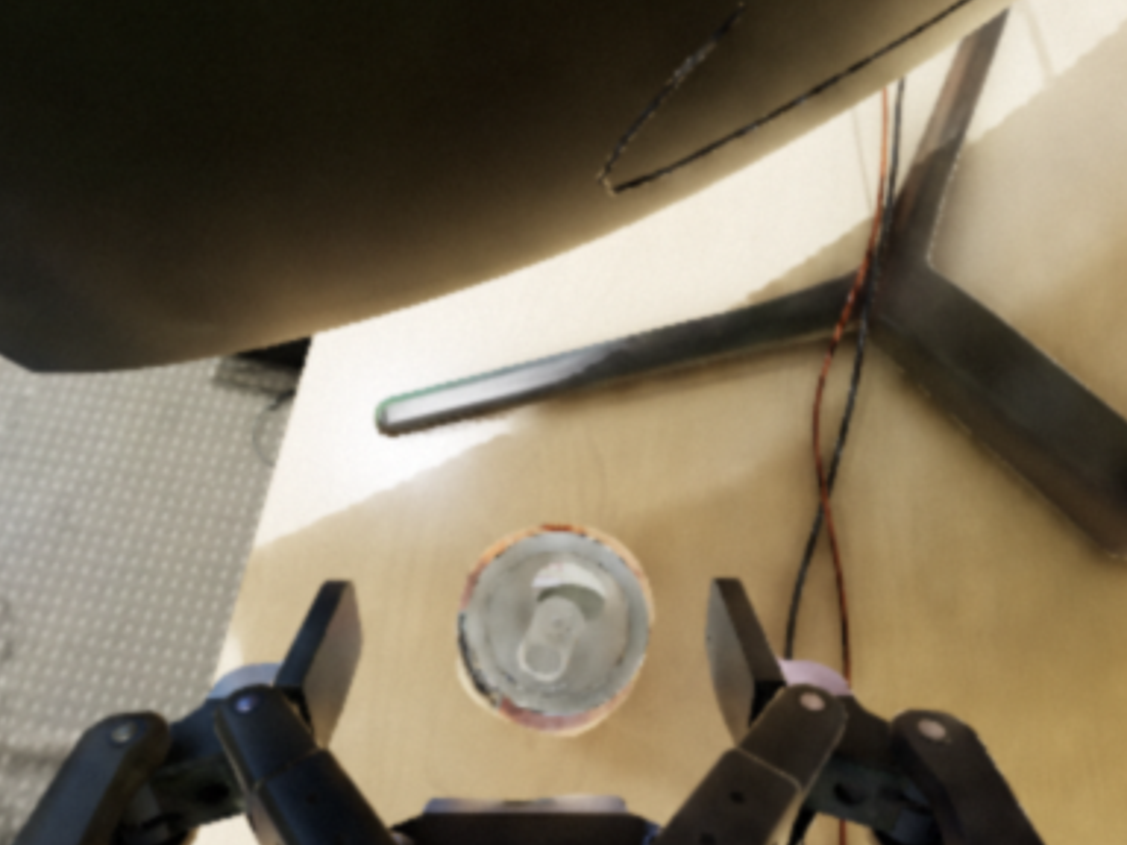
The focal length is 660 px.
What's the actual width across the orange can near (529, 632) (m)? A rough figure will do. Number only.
0.06
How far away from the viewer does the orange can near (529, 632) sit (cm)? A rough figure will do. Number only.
19
